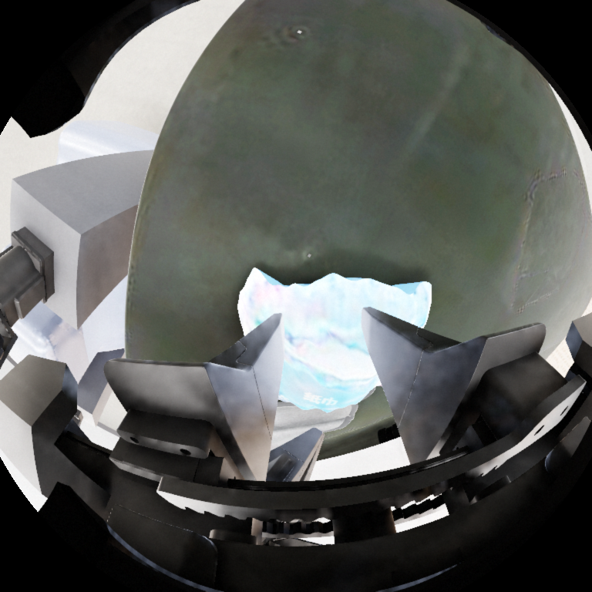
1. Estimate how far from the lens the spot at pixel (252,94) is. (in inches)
3.6 in
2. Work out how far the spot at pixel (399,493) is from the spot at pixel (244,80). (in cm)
16.6 cm
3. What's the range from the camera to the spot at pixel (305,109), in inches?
3.9 in
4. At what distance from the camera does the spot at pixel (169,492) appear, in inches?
0.9 in
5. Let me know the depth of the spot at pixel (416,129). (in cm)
10.2 cm
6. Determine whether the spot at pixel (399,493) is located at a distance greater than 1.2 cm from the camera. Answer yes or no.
yes
